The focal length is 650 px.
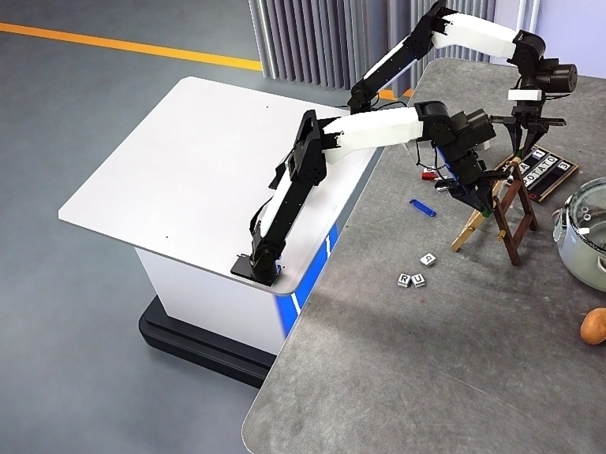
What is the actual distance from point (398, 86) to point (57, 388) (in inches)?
76.65

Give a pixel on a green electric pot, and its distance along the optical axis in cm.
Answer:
(587, 256), 134.1 cm

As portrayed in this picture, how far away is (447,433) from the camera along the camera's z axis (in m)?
1.233

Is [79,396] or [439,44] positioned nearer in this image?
[439,44]

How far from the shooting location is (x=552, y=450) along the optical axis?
46.76 inches

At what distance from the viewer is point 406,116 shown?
120.8cm

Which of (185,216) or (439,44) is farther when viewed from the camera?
(185,216)

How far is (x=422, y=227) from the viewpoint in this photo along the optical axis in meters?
1.584

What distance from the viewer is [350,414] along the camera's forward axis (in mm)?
1283

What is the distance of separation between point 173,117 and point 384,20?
4.386ft

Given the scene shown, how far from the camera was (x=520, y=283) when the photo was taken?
144.0 cm

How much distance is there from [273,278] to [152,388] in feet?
3.140

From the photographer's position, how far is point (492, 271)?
1471 millimetres

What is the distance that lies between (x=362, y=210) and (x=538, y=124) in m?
0.467

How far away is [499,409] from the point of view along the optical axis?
125.2 cm

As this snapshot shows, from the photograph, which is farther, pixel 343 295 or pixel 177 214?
pixel 177 214

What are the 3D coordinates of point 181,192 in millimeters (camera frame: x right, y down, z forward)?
(-329, -93, 1757)

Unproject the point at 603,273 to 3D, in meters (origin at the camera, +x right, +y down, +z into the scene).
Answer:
(0.620, 0.097, 1.337)
